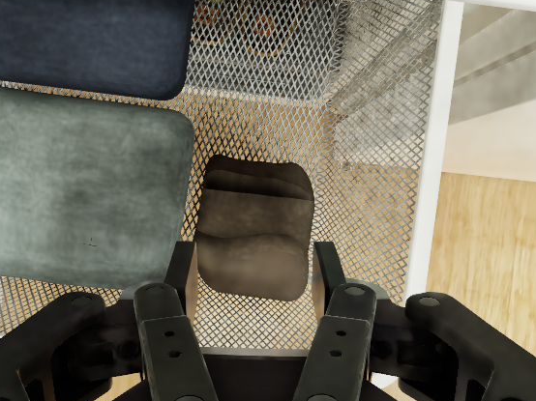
Q: the brown folded cloth at (253, 199) how wide
Roughly is fine. Write numbers in words.
A: Nine centimetres.
Q: What is the depth value of the brown folded cloth at (253, 199)? Roughly is fine. Write numbers in words.
A: Forty-seven centimetres.
